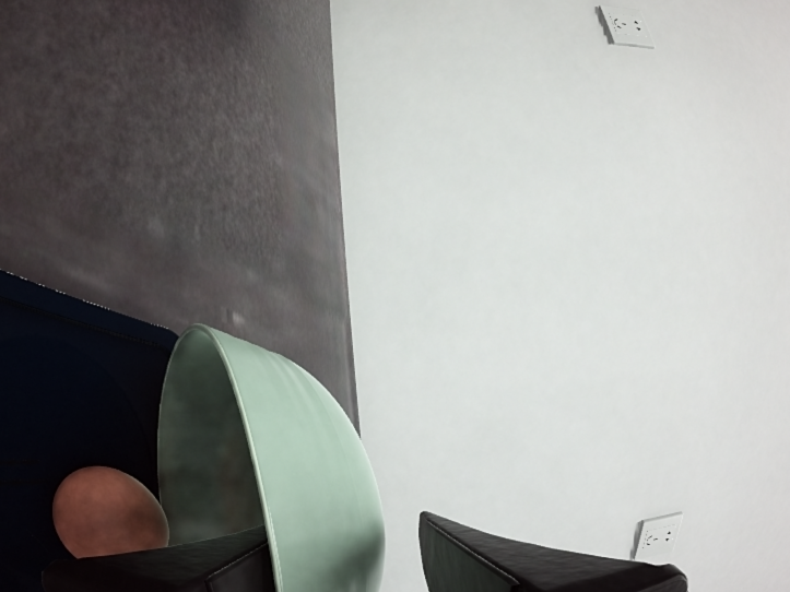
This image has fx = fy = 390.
In the camera on the hand, pixel <134, 177> is how much up or down from the gripper center line? Measure in m.
Answer:
Up 0.135 meters.
Compute the lateral displacement of pixel <134, 177> from the center of the fingertips. Measure in m.
Answer:
Left 0.122 meters.
Is the separation between pixel <158, 186> and the tool tip below 0.4 meters?
Answer:
Yes.
Based on this wrist cam shot, is pixel <291, 345> left of where the TCP is now?
Answer:
Yes.
